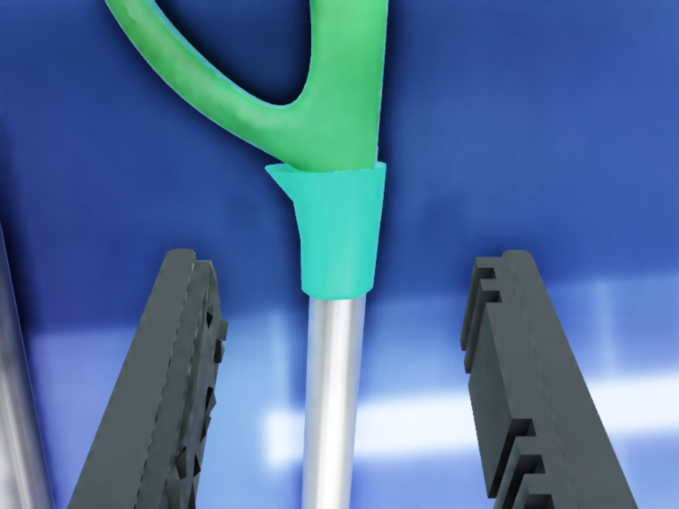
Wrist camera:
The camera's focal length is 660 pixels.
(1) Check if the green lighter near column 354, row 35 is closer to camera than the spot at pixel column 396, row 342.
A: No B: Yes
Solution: B
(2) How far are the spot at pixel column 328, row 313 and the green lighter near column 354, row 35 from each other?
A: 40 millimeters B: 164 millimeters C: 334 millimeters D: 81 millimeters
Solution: A
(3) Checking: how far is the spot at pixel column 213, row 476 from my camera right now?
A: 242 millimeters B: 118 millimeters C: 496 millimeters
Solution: B
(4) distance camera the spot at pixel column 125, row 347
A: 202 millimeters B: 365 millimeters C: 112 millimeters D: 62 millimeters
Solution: C
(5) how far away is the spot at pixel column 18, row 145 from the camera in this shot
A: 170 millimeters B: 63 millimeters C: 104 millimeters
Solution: C
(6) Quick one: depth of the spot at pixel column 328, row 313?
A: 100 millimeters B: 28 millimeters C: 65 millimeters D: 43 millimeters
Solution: A
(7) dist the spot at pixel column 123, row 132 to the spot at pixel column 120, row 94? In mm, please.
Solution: 6 millimeters
